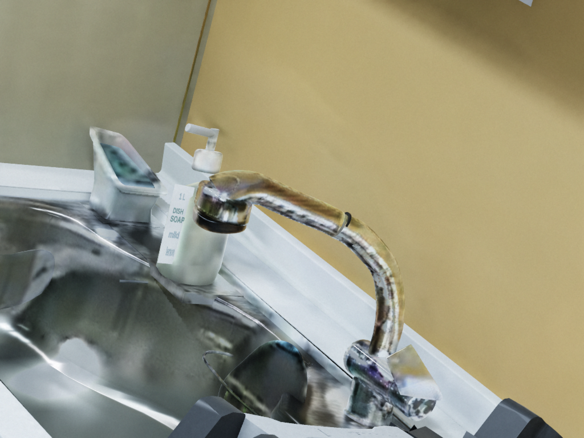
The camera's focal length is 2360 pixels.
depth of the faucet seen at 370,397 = 2.65m
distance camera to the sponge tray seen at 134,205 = 3.15m
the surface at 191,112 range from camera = 3.32m
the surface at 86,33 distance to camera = 3.20m
